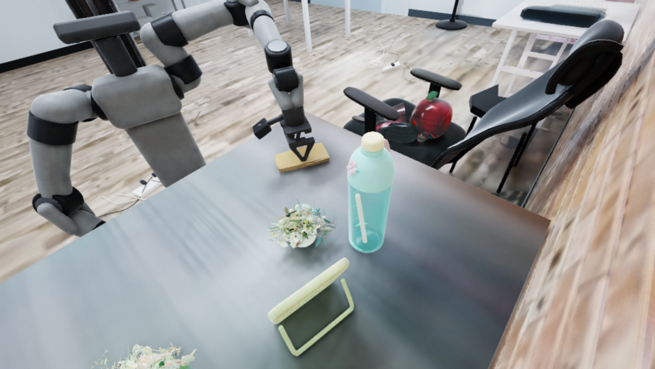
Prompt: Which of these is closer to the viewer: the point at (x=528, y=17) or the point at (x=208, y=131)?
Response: Going with the point at (x=528, y=17).

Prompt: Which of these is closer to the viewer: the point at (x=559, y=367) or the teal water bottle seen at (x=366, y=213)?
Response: Going with the point at (x=559, y=367).

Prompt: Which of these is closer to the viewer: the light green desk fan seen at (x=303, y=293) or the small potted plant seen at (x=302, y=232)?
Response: Going with the light green desk fan.

